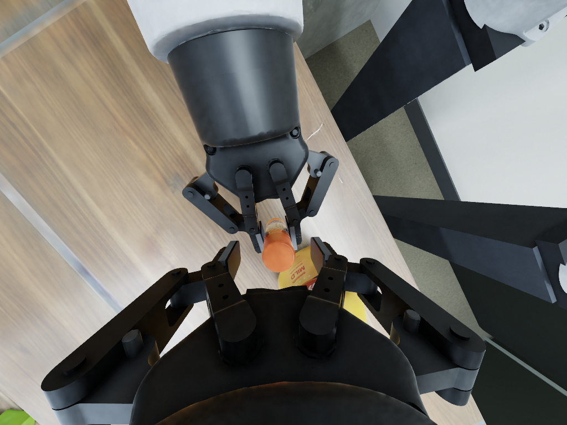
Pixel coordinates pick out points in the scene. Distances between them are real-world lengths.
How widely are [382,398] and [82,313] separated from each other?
462 millimetres

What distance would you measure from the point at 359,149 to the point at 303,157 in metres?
1.18

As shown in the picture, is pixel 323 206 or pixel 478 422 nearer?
pixel 323 206

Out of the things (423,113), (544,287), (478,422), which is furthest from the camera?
(423,113)

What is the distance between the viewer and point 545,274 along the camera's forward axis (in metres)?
0.33

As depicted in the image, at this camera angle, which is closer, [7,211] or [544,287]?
[7,211]

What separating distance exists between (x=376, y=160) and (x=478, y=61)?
0.96 m

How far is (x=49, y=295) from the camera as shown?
274mm

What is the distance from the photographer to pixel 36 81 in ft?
0.76

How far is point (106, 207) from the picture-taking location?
25.9 centimetres

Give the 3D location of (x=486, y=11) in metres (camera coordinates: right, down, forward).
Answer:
(0.274, -0.270, 0.223)

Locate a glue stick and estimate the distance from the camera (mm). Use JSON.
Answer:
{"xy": [279, 223], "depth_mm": 195}

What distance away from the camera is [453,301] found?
4.418 ft

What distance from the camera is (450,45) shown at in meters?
0.27

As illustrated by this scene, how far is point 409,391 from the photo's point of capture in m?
0.04

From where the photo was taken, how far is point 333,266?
100mm

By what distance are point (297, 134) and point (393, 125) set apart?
1.34m

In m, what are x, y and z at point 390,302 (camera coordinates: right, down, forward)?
(0.052, 0.043, 0.080)
